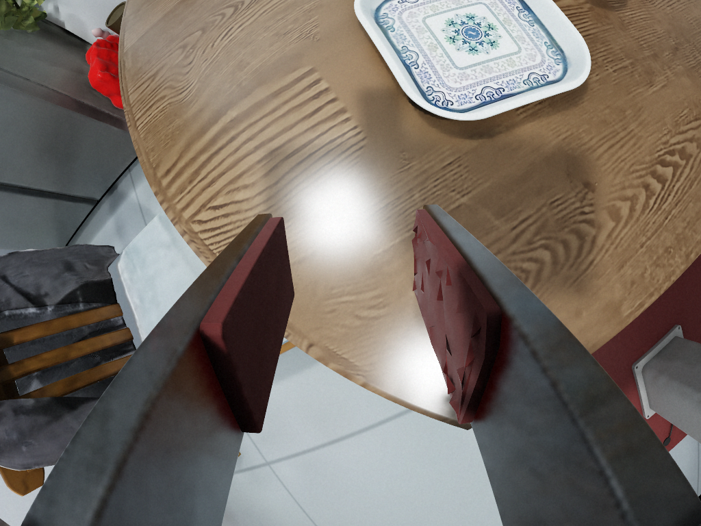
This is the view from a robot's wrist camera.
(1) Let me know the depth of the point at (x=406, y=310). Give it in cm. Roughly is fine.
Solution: Approximately 20 cm.
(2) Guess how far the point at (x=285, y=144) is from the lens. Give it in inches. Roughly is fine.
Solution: Approximately 9 in.
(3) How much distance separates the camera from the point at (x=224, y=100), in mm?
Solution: Approximately 230 mm.
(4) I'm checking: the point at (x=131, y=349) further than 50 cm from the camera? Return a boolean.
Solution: True
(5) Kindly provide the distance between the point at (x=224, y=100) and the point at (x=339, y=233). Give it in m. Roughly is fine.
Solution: Approximately 0.15 m.
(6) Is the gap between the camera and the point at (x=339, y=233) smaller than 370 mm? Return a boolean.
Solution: True
